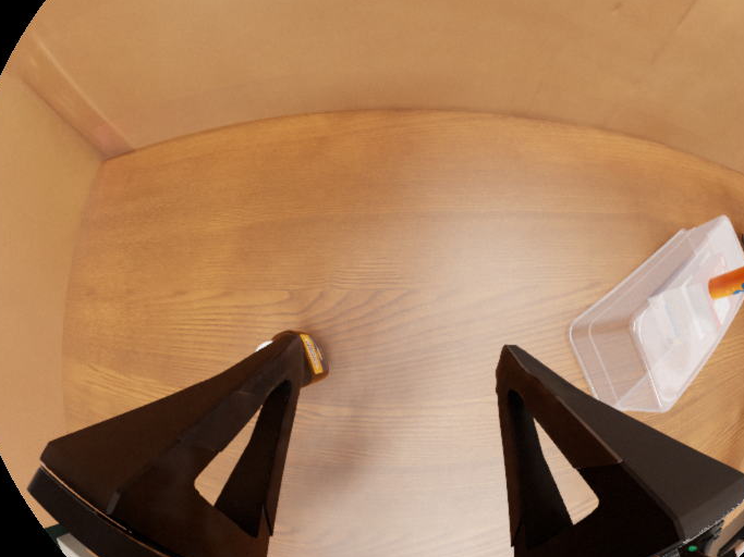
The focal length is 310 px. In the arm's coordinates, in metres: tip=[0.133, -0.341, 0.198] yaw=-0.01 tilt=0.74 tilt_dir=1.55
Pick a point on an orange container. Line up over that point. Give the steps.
Orange container: pixel (735, 286)
Where the gripper would land: (397, 350)
Gap right in the picture ~ 0.353 m
Gap up in the picture ~ 0.046 m
Picture right, in the arm's axes = (cos(yaw), sin(yaw)) = (cos(-0.01), sin(-0.01)) = (1.000, -0.010)
Picture up, in the arm's axes = (-sin(yaw), cos(yaw)) = (0.010, 1.000)
Move = gap right * picture right + gap up * picture up = 0.353 * (1.000, -0.010) + 0.046 * (0.010, 1.000) = (0.353, 0.042) m
Goal = tip + move = (0.133, -0.341) + (0.353, 0.042) = (0.486, -0.299) m
Distance to move = sqrt(0.353**2 + 0.042**2) = 0.355 m
Already lined up (within 0.02 m)? 0.355 >= 0.02, so no
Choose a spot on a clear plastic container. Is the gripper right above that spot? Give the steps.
Clear plastic container: pixel (679, 317)
Where the gripper would land: (397, 350)
Gap right in the picture ~ 0.284 m
Gap up in the picture ~ 0.023 m
Picture right, in the arm's axes = (cos(yaw), sin(yaw)) = (cos(-0.01), sin(-0.01)) = (1.000, -0.010)
Picture up, in the arm's axes = (-sin(yaw), cos(yaw)) = (0.010, 1.000)
Move = gap right * picture right + gap up * picture up = 0.284 * (1.000, -0.010) + 0.023 * (0.010, 1.000) = (0.284, 0.020) m
Goal = tip + move = (0.133, -0.341) + (0.284, 0.020) = (0.417, -0.321) m
Distance to move = sqrt(0.284**2 + 0.020**2) = 0.285 m
Lined up (within 0.02 m)? 0.285 >= 0.02, so no
